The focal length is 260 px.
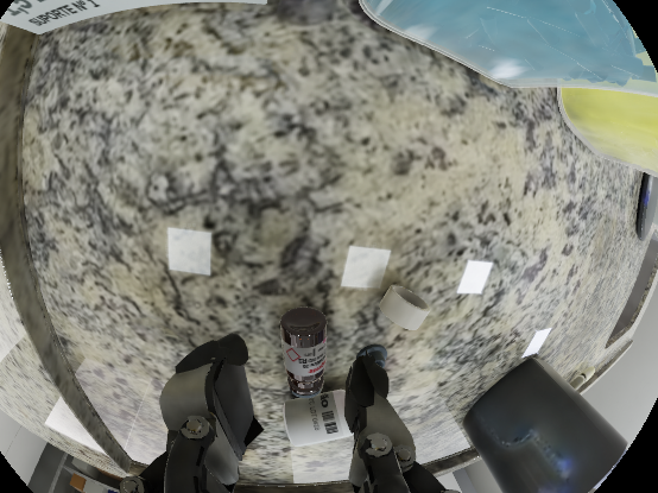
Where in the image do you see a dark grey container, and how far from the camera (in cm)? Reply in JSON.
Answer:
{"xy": [511, 428], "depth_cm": 16.0}

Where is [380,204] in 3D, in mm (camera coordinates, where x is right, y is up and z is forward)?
(23, 18, 114)

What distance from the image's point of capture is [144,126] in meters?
0.082

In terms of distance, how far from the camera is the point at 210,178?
9.7 centimetres

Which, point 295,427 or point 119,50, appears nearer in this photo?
point 119,50

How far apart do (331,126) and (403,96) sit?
0.035 meters

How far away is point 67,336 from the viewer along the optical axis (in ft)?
0.355

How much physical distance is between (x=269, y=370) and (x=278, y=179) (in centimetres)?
10.7

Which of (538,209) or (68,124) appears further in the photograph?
(538,209)

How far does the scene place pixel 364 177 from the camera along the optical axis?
0.355ft

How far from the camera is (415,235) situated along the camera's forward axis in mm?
123

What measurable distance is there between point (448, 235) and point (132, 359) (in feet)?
0.658

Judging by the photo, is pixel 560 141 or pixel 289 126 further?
pixel 560 141

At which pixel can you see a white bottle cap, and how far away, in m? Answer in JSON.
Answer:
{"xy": [407, 317], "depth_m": 0.112}

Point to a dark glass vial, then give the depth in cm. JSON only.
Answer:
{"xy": [305, 345], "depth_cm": 10.8}

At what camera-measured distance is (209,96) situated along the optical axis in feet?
0.276

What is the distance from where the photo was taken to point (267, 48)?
0.081 m

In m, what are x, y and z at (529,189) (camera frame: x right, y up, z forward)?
(0.125, 0.034, 0.128)

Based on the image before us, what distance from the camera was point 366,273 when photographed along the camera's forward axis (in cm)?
12.6

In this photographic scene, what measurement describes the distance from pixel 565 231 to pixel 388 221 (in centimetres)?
16.7
